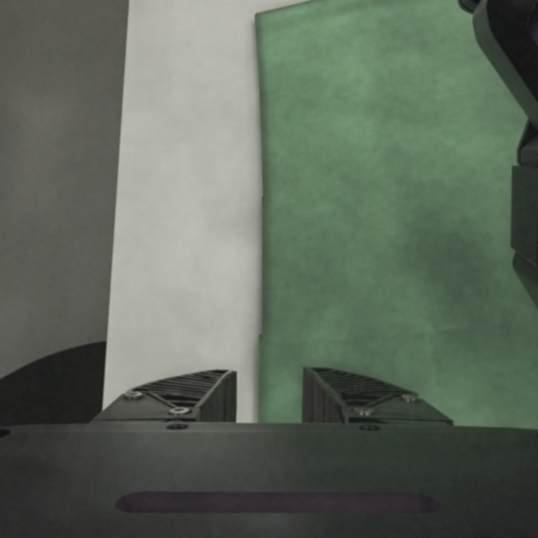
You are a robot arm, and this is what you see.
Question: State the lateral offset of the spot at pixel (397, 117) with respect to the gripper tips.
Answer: right by 6.6 centimetres

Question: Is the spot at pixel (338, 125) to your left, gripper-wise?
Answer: no

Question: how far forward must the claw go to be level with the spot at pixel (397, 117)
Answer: 6.0 centimetres

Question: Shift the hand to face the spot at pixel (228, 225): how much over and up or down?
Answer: left by 2.1 centimetres; up by 7.6 centimetres

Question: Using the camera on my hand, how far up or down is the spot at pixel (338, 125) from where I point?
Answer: up by 13.0 centimetres

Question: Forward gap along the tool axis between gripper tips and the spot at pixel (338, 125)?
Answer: 6.6 centimetres

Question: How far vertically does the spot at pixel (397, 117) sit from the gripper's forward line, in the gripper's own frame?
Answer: up by 13.1 centimetres

